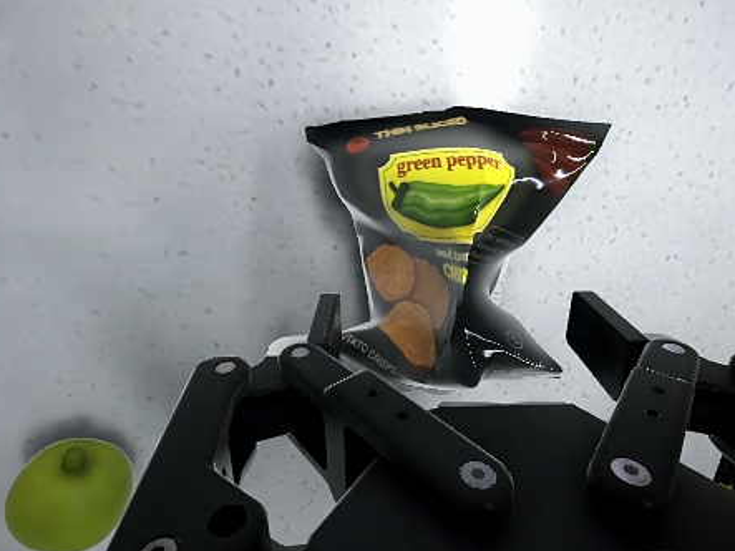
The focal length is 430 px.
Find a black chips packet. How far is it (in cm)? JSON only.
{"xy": [448, 327], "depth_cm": 16.5}
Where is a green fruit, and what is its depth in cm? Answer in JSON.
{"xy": [72, 498], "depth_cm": 21.6}
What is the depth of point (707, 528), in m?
0.068
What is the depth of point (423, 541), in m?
0.066
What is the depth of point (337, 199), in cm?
22.2
